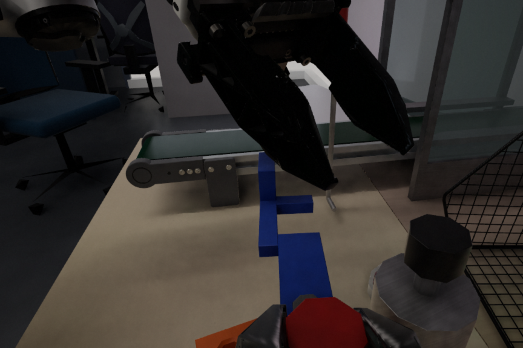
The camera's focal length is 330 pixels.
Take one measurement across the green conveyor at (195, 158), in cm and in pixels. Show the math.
Real span ~ 16.0 cm
Opposite edges: (141, 145), (250, 173)
Apparent span = sqrt((250 - 141)**2 + (173 - 145)**2) = 113 px
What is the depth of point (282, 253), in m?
0.131
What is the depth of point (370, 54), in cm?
14.8
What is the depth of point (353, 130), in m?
0.505
